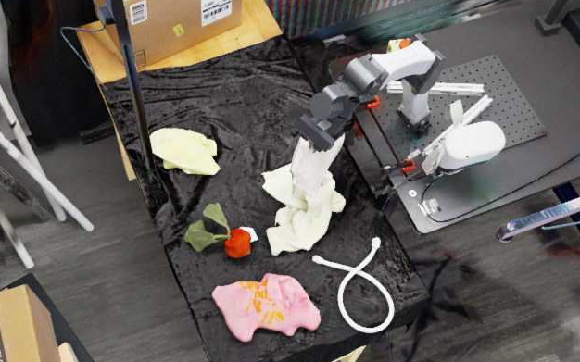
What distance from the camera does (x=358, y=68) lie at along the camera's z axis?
1.50 metres

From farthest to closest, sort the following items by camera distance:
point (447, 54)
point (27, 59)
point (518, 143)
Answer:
point (27, 59) → point (447, 54) → point (518, 143)

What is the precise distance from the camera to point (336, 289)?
72.53 inches

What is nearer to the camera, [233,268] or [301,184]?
[301,184]

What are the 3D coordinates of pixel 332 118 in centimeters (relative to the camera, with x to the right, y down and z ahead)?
(9.3, -14.0, 156.0)

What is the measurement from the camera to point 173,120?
204.2cm

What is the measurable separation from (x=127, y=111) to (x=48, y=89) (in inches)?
27.84

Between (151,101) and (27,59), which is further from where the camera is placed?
(27,59)

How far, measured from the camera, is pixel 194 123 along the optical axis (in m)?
2.05

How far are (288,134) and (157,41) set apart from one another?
0.48m

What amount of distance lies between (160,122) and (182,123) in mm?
64

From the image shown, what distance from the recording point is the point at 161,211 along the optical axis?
1903mm

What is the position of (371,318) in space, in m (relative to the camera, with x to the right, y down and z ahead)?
(0.210, 0.358, 1.811)

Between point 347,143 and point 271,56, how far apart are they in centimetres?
98.2

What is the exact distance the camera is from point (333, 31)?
10.653 feet

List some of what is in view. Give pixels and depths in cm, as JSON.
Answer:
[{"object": "pale yellow cloth", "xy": [172, 146], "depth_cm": 196.3}, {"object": "white tube", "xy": [18, 243], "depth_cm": 265.0}, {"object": "white rounded equipment", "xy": [483, 139], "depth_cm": 176.4}]

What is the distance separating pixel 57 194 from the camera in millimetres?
2622

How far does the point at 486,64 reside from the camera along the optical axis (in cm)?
214.7
